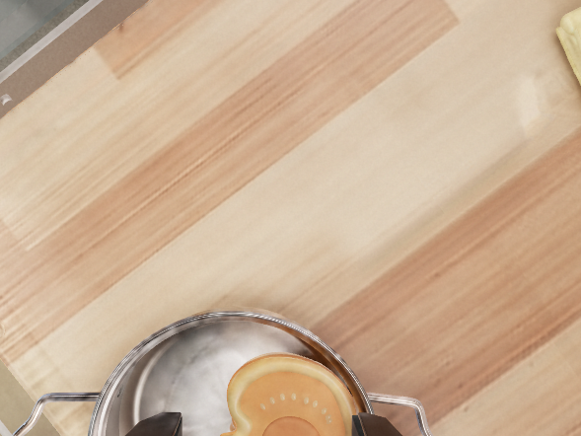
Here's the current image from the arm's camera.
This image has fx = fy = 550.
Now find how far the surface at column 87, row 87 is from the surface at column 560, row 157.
18.2 cm.
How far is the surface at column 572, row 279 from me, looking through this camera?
21.7 cm.
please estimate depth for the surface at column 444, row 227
21.4 cm.
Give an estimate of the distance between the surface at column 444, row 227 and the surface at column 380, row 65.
6.6 cm.
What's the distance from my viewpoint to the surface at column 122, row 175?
20.8 cm.
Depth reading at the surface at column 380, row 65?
20.8 cm.
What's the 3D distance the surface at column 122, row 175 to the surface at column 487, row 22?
15.0 cm.
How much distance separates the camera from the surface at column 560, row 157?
21.3 cm.
